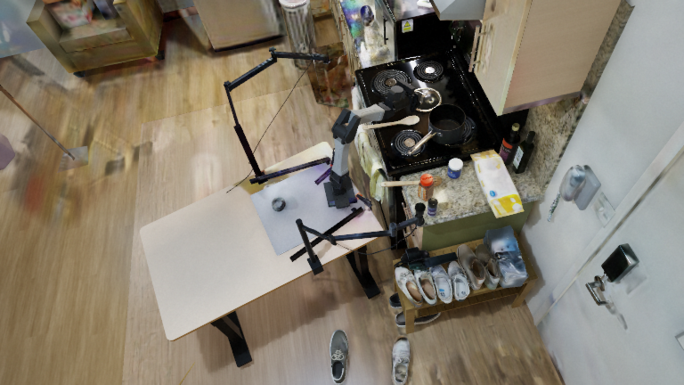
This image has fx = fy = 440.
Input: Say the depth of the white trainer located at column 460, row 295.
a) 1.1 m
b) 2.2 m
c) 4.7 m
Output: b
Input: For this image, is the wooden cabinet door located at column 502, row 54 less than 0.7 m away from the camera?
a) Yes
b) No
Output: b
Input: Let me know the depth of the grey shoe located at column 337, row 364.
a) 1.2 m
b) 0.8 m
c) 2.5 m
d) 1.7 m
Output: c
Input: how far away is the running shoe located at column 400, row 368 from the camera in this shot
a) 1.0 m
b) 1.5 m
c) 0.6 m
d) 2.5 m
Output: d
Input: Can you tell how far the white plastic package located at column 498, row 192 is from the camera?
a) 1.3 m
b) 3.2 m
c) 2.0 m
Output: c
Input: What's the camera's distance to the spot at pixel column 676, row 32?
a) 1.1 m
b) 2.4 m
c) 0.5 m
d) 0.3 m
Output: a
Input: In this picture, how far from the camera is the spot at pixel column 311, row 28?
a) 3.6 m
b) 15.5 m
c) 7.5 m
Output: a
